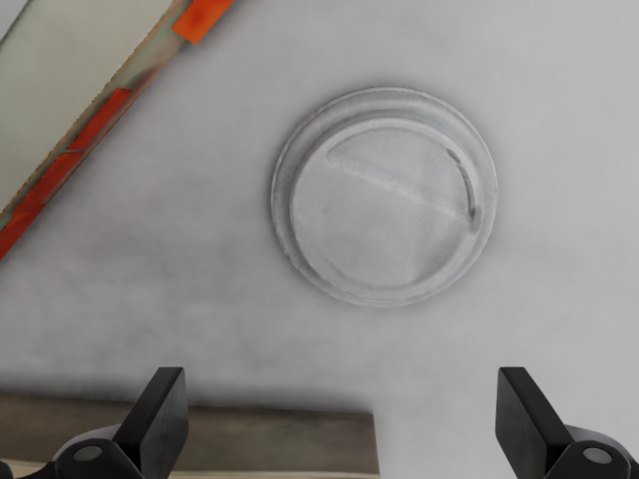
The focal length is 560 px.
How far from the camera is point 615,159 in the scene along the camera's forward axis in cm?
22.4

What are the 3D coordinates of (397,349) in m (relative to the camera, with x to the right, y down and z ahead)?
(0.036, 0.050, 0.256)

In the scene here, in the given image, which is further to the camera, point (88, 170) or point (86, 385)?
point (86, 385)

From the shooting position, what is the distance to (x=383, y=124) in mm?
203

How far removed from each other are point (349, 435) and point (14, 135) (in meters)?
0.18

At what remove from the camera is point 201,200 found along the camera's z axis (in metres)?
0.24

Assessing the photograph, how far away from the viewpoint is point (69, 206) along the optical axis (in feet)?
0.78

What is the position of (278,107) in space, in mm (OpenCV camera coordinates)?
(-16, -52, 222)

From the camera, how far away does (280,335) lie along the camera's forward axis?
0.26 meters

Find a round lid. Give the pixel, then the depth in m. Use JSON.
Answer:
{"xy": [410, 166], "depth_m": 0.212}

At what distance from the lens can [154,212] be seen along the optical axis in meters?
0.24

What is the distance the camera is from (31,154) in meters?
0.19

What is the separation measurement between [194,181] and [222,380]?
9.4 centimetres

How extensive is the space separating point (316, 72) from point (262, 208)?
59 mm

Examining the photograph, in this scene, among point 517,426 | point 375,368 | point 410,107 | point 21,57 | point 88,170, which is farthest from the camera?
point 375,368

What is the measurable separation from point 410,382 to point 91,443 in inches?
6.73

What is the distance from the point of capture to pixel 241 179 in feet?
0.76

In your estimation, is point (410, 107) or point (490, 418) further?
point (490, 418)
